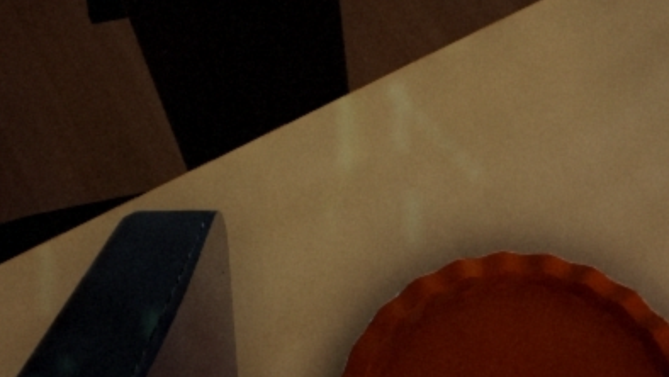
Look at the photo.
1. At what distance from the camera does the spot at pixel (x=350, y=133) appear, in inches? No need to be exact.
5
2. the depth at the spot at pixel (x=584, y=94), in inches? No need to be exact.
5
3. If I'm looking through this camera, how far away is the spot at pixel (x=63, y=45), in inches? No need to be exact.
41
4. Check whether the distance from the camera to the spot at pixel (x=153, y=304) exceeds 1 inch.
yes
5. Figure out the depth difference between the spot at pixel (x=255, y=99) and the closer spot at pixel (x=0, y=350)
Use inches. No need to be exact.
20
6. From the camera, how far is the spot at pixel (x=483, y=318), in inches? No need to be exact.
4
